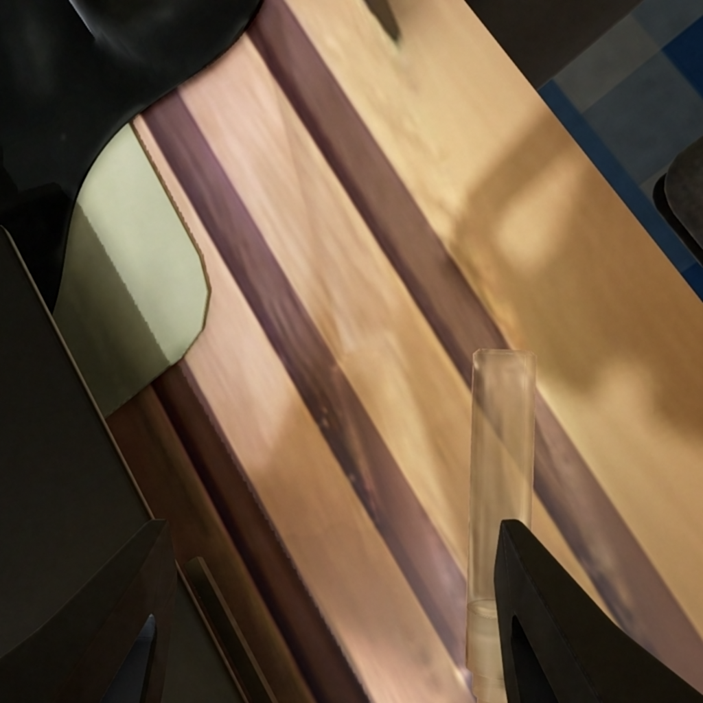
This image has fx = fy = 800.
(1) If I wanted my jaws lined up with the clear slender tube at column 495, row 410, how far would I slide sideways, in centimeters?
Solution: right: 3
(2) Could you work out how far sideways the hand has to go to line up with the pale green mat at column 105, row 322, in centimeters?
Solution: left: 7
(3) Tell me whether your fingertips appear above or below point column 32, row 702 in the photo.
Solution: above
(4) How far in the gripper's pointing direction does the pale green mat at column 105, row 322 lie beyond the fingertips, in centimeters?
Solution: 11
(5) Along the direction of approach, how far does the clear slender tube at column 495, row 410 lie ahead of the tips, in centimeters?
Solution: 4
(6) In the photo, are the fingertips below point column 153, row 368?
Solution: yes
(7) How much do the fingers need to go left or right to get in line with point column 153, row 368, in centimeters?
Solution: left: 5
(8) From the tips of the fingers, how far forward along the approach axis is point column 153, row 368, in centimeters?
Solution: 9
